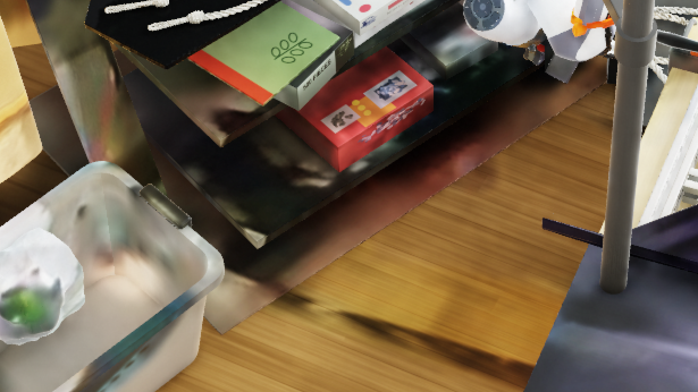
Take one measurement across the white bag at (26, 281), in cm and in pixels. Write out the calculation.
Actual span ≈ 16.5 cm
Endpoints: (5, 249), (57, 328)
Apparent span = √((57 − 5)² + (328 − 249)²) = 95 px
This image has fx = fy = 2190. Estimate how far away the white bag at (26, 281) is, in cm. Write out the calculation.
Distance = focal length × actual span ÷ apparent span = 2190 × 16.5 ÷ 95 = 380.4 cm
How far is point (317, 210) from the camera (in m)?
3.851
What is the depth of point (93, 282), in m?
3.844
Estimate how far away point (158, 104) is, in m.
3.990
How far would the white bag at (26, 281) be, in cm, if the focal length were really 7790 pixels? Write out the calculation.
Distance = focal length × actual span ÷ apparent span = 7790 × 16.5 ÷ 95 = 1353.0 cm
